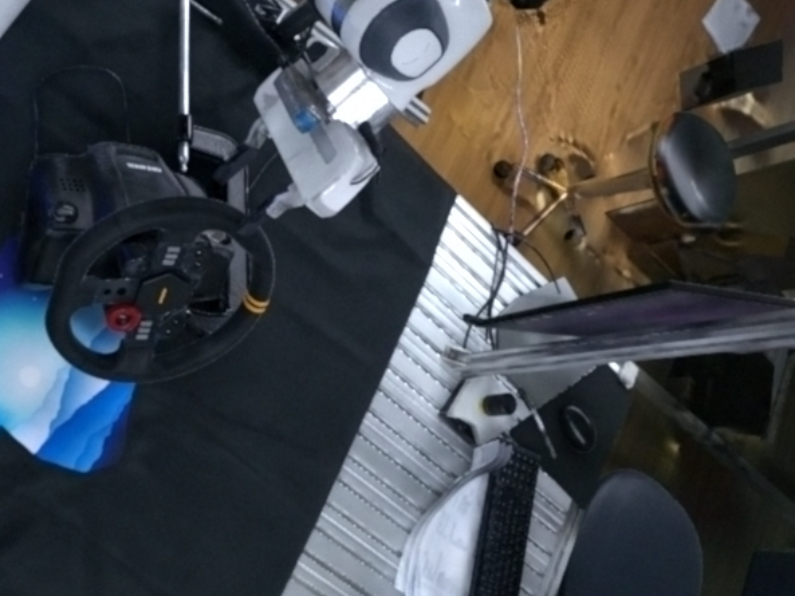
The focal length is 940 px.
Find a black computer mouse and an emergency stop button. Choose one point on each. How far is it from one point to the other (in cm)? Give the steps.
Black computer mouse: at (579, 430), depth ~ 164.3 cm
Emergency stop button: at (473, 405), depth ~ 151.4 cm
Gap across the image ~ 21.8 cm
Depth gap = 164.3 - 151.4 = 12.9 cm
Straight-line distance = sqrt(gap across the image**2 + depth gap**2) = sqrt(21.8**2 + 12.9**2) = 25.3 cm
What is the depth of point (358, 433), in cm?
144.1
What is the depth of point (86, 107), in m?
1.25
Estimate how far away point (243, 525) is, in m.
1.30
